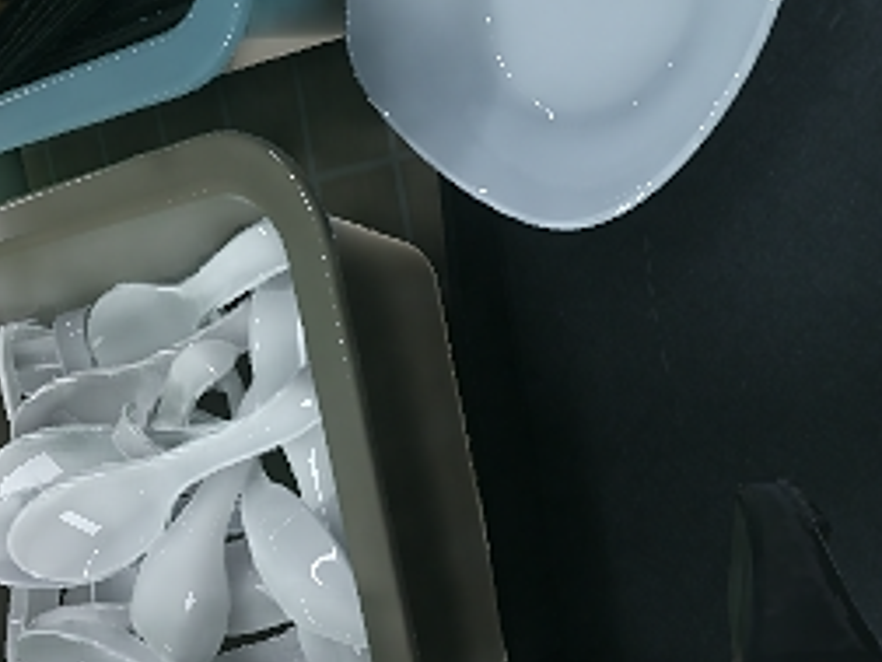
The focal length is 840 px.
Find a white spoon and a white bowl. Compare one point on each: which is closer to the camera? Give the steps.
White spoon: at (187, 625), depth ≈ 29.5 cm
White bowl: at (568, 64), depth ≈ 25.6 cm
Comparison: 25.6 < 29.5
Closer to the camera: white bowl
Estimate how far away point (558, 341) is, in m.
0.278
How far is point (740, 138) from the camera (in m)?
0.240
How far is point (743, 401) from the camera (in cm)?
25.3
